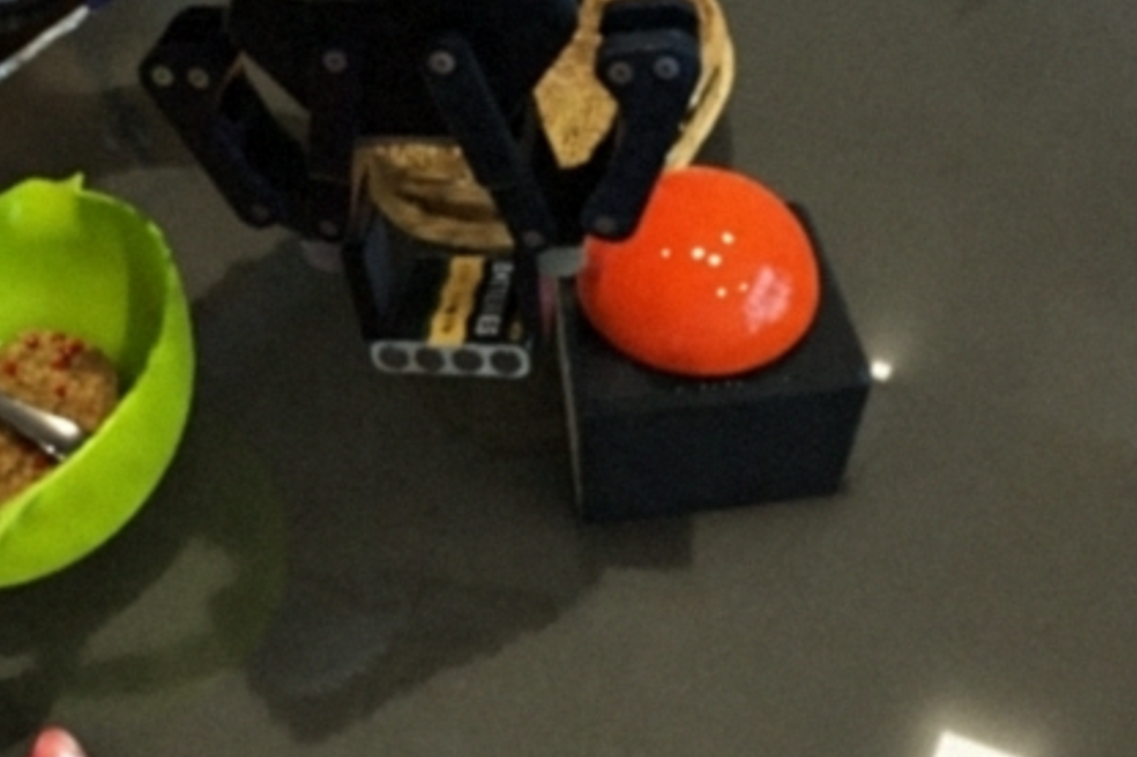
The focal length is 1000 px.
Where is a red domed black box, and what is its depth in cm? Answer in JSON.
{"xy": [703, 416], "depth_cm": 33.3}
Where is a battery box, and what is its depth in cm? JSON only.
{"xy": [466, 337], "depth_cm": 28.0}
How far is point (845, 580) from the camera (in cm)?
35.2
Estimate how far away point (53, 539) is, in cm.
32.8
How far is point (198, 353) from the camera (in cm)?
46.7
